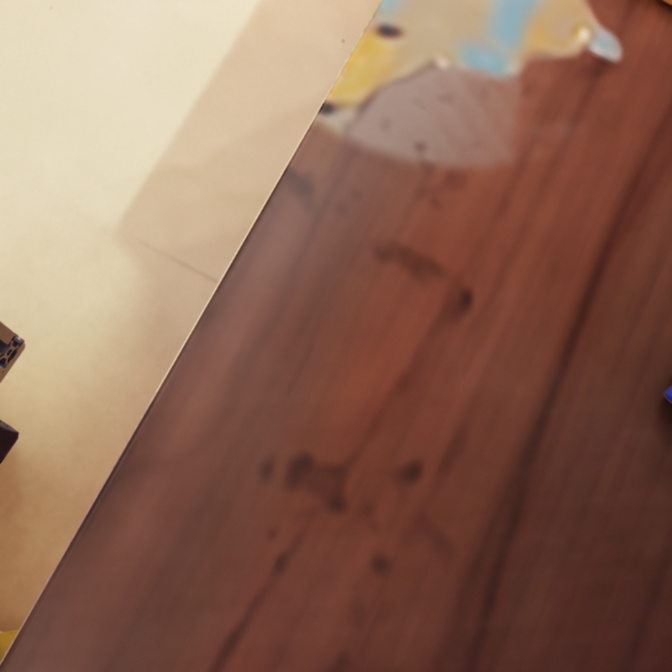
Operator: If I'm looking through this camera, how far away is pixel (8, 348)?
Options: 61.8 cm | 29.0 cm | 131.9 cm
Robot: 61.8 cm
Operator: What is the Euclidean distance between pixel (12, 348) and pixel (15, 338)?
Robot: 1.3 cm.
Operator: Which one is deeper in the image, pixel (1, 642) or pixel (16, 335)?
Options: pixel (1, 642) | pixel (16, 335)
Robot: pixel (1, 642)
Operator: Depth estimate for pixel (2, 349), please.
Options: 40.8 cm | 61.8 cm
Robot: 61.8 cm
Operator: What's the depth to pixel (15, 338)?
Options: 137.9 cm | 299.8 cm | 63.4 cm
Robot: 63.4 cm
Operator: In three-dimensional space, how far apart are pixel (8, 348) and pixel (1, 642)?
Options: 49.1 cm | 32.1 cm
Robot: 32.1 cm
